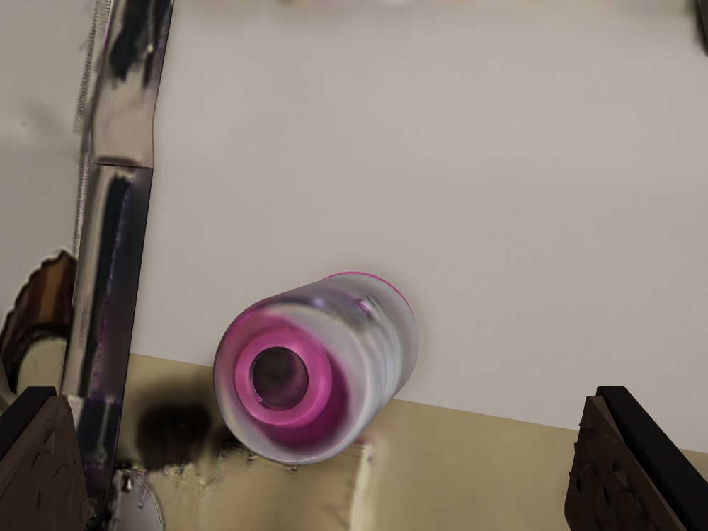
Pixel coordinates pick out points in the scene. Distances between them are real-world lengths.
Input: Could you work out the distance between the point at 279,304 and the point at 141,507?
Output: approximately 19.2 cm
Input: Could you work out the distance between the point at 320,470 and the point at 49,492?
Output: approximately 20.9 cm
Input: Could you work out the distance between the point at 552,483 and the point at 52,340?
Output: approximately 26.1 cm
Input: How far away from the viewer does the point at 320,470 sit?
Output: approximately 27.8 cm
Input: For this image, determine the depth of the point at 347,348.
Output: approximately 16.0 cm
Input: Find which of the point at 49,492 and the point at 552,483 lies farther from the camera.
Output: the point at 552,483
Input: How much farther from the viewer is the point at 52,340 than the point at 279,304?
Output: approximately 14.1 cm
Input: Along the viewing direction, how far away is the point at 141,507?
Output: approximately 29.3 cm
